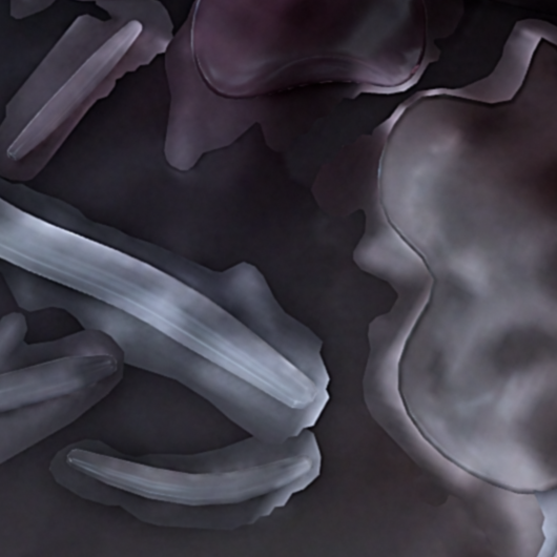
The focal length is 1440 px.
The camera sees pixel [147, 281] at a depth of 0.211 m.
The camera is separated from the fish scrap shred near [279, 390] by 0.207 m.
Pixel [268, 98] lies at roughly 0.234 m from the camera.
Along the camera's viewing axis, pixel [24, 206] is 0.219 m out.
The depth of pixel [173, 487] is 0.200 m.
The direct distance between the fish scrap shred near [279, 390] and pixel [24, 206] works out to 0.049 m.
